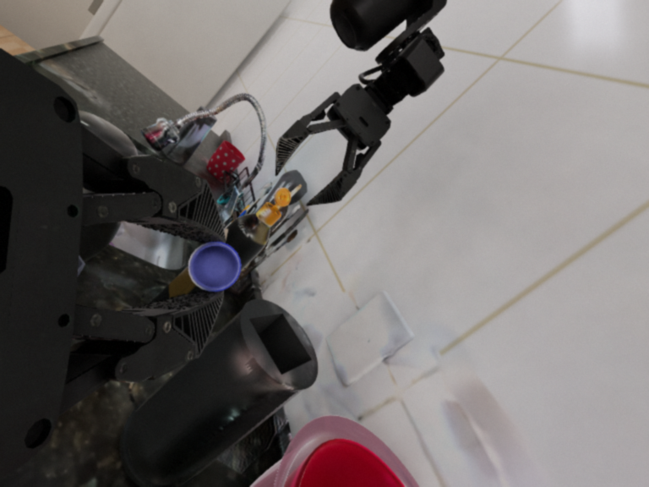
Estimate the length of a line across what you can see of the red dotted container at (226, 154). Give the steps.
Actual size ≈ 13.5 cm
Opposite edges: (210, 174), (236, 148)
Apparent size = √((236 - 210)² + (174 - 148)²) = 37 px
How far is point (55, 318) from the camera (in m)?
0.067
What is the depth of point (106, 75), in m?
0.972
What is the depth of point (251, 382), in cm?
27.1
